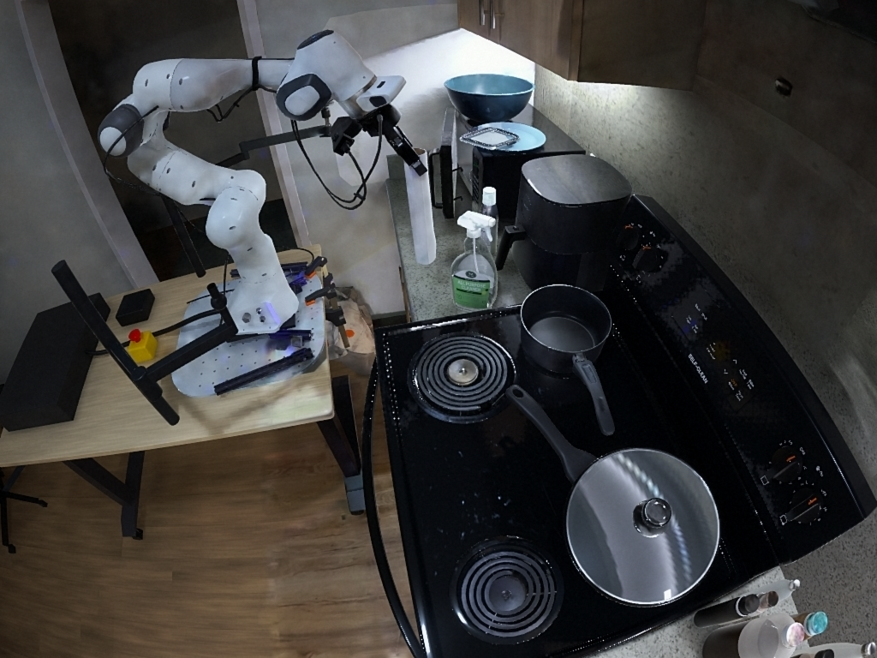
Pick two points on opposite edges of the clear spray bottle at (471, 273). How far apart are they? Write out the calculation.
Actual size ≈ 11.4 cm
Edge pixels: (450, 273), (497, 273)
Apparent size = 497 − 450 = 47 px
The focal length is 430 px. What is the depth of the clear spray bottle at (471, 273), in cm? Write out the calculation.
Depth = focal length × actual size / apparent size = 430 × 11.4 / 47 = 104.3 cm
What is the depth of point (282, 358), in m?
1.017
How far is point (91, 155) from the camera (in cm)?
131.3
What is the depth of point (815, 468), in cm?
41.3
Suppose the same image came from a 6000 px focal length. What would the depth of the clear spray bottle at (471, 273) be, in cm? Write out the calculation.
Depth = focal length × actual size / apparent size = 6000 × 11.4 / 47 = 1455.3 cm
